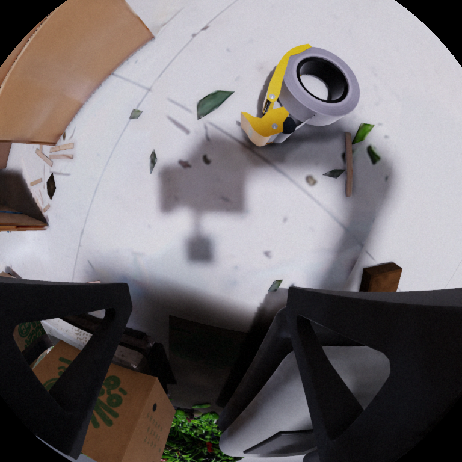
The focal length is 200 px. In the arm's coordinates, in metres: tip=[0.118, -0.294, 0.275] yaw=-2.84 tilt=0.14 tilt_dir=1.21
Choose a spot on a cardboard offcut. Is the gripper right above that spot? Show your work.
Cardboard offcut: pixel (348, 189)
Where the gripper would land: (235, 213)
Offset right in the picture: about 0.169 m
Offset up in the picture: about 0.043 m
Picture right, in the arm's axes = (cos(yaw), sin(yaw)) = (cos(-2.84), sin(-2.84)) = (-0.955, -0.297)
Picture up, in the arm's axes = (-sin(yaw), cos(yaw)) = (0.297, -0.955)
Move = offset right * picture right + offset up * picture up = 0.169 * (-0.955, -0.297) + 0.043 * (0.297, -0.955) = (-0.149, -0.091) m
New position = tip + move = (0.118, -0.294) + (-0.149, -0.091) = (-0.031, -0.385) m
Distance to move = sqrt((-0.149)^2 + (-0.091)^2) = 0.175 m
Lined up (within 0.02 m)? 0.175 >= 0.02, so no
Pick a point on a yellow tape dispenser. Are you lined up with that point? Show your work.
Yellow tape dispenser: pixel (293, 68)
Where the gripper would land: (235, 213)
Offset right in the picture: about 0.074 m
Offset up in the picture: about 0.196 m
Picture right, in the arm's axes = (cos(yaw), sin(yaw)) = (cos(-2.84), sin(-2.84)) = (-0.955, -0.297)
Picture up, in the arm's axes = (-sin(yaw), cos(yaw)) = (0.297, -0.955)
Move = offset right * picture right + offset up * picture up = 0.074 * (-0.955, -0.297) + 0.196 * (0.297, -0.955) = (-0.012, -0.209) m
New position = tip + move = (0.118, -0.294) + (-0.012, -0.209) = (0.106, -0.503) m
Distance to move = sqrt((-0.012)^2 + (-0.209)^2) = 0.209 m
Lined up (within 0.02 m)? 0.209 >= 0.02, so no
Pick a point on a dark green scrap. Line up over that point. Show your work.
Dark green scrap: pixel (216, 101)
Where the gripper would land: (235, 213)
Offset right in the picture: about -0.026 m
Offset up in the picture: about 0.166 m
Picture right, in the arm's axes = (cos(yaw), sin(yaw)) = (cos(-2.84), sin(-2.84)) = (-0.955, -0.297)
Picture up, in the arm's axes = (-sin(yaw), cos(yaw)) = (0.297, -0.955)
Move = offset right * picture right + offset up * picture up = -0.026 * (-0.955, -0.297) + 0.166 * (0.297, -0.955) = (0.074, -0.151) m
New position = tip + move = (0.118, -0.294) + (0.074, -0.151) = (0.192, -0.445) m
Distance to move = sqrt(0.074^2 + (-0.151)^2) = 0.168 m
Lined up before the move (within 0.02 m)? 0.168 >= 0.02, so no
